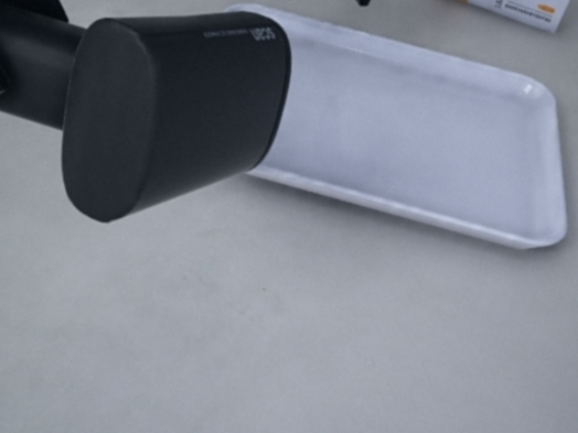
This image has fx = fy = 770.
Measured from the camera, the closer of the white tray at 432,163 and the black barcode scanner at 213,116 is the black barcode scanner.
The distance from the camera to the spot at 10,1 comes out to 0.307m.
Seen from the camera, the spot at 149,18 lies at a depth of 0.266m.
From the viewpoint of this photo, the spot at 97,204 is 0.274m away.
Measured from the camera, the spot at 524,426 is 0.376m away.
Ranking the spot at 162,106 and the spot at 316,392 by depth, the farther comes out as the spot at 316,392.
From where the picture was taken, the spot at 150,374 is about 0.362m away.
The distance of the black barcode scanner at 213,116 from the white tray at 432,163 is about 0.257m.
